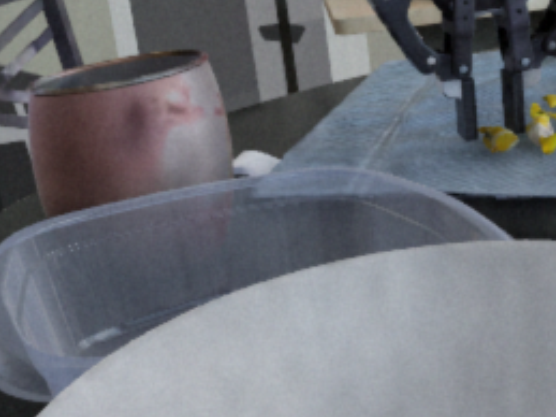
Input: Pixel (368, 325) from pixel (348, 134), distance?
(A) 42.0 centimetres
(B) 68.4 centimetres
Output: (A)
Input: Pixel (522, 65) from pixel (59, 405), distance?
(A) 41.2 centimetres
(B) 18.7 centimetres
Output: (A)
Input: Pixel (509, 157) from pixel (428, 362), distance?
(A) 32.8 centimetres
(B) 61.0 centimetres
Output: (A)
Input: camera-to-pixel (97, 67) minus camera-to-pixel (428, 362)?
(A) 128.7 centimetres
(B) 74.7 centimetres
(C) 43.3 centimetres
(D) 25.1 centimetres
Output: (D)
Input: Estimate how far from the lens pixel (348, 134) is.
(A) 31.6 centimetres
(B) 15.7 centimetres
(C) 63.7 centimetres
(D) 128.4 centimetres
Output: (C)
